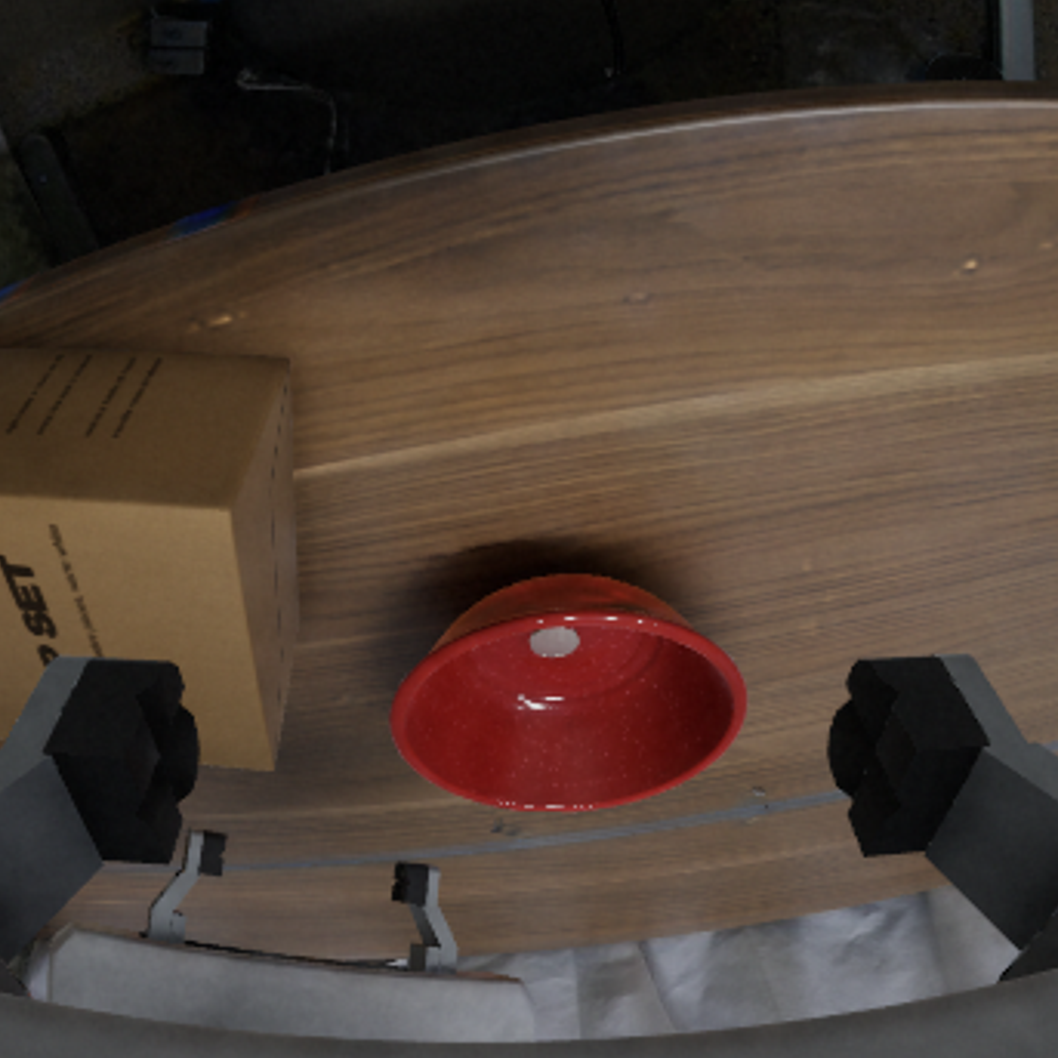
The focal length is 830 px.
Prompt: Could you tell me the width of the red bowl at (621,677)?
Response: Roughly 6.0 inches.

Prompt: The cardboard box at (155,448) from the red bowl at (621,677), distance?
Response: Roughly 10.6 inches.

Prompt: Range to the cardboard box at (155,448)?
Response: Roughly 9.8 inches.

